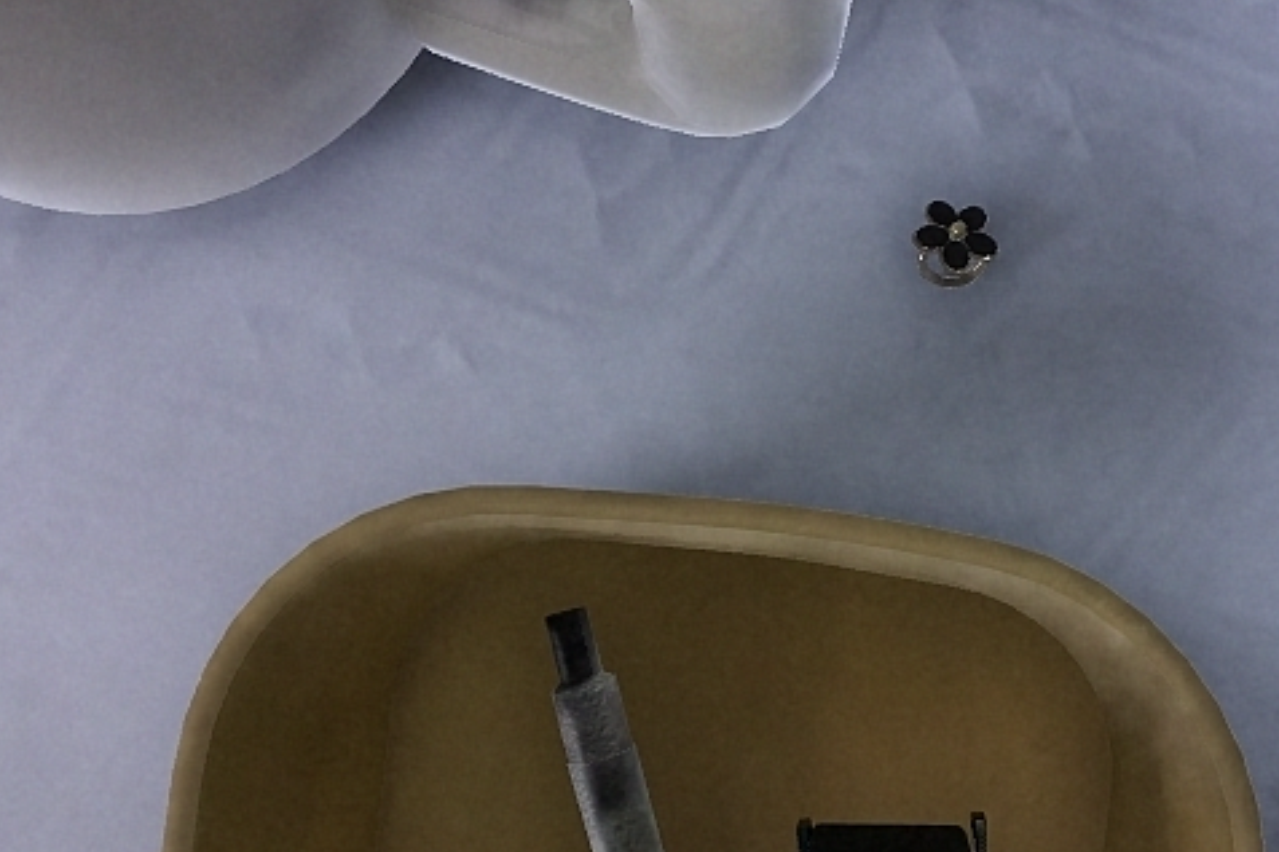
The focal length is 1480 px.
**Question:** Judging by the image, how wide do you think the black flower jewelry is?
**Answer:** 1.2 cm.

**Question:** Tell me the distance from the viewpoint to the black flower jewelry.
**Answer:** 20.4 cm.

